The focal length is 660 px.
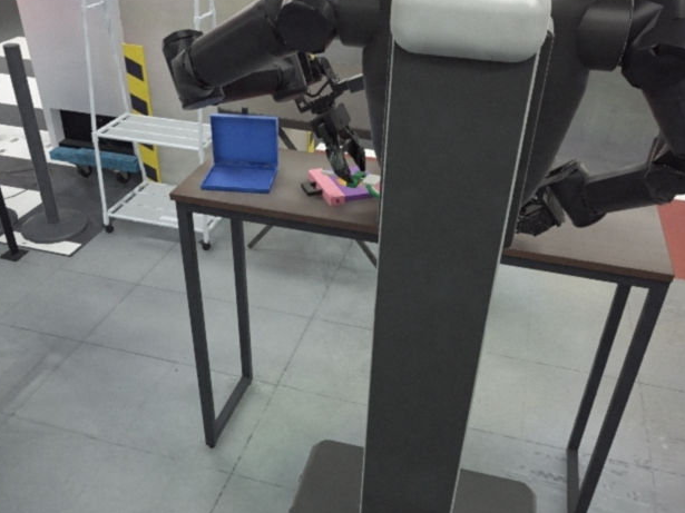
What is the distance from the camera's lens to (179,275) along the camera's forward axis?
285.6 centimetres

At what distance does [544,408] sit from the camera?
88.26 inches

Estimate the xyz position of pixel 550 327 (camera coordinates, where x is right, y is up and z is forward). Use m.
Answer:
(0.830, -0.284, 2.618)

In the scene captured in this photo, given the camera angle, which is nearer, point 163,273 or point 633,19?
point 633,19

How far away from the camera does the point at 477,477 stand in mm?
1626

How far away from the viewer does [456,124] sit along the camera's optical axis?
0.708m

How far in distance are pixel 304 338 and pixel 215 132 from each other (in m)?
1.081

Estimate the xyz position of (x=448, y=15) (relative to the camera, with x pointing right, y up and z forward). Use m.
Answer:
(0.102, 0.233, 0.633)

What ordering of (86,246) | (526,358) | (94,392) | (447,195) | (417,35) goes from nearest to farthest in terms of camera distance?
(417,35) < (447,195) < (94,392) < (526,358) < (86,246)

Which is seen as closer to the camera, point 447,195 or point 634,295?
point 447,195

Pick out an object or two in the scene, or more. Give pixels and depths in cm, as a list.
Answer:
- post [28,114]: 282.5 cm
- blue box [246,138]: 165.8 cm
- white wheeled rack [195,136]: 296.5 cm
- table [643,244]: 142.3 cm

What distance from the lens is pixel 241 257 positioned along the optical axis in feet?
6.556

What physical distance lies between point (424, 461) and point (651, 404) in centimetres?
160.4

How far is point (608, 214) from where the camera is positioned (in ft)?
5.034

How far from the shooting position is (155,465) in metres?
1.996

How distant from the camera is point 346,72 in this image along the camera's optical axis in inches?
117.12

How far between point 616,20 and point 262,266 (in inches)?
89.48

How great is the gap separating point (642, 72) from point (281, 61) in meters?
0.700
